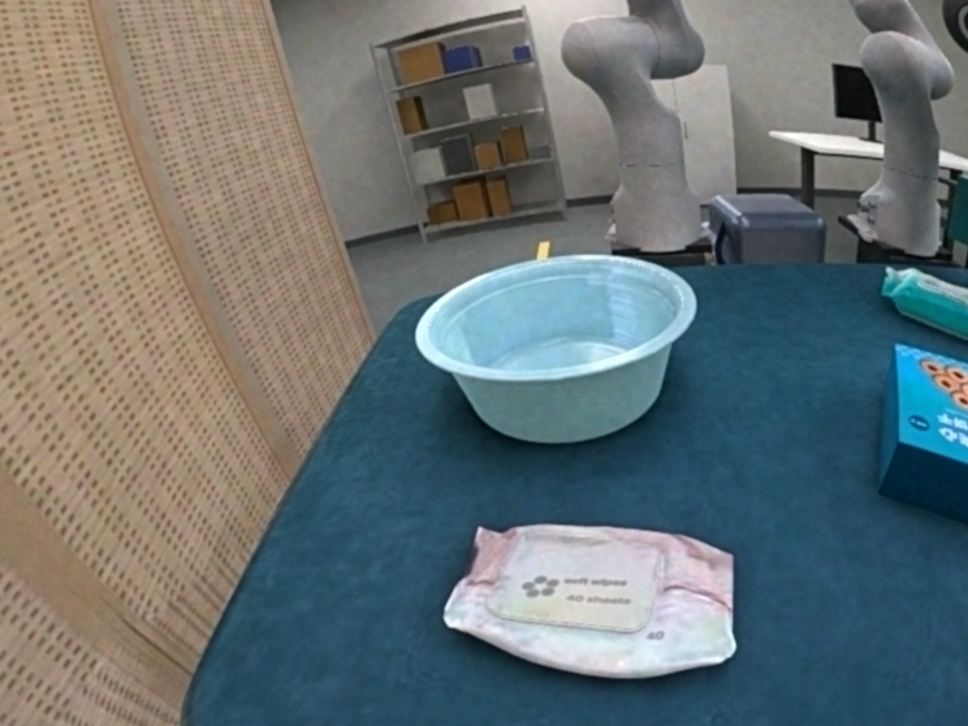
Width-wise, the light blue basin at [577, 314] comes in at 21 centimeters.
